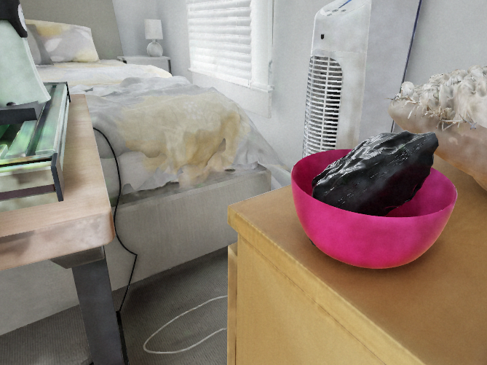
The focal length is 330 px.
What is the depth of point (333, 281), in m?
0.22
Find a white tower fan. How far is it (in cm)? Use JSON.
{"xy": [341, 130], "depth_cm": 76.8}
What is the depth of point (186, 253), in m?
1.13
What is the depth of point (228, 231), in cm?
121.4
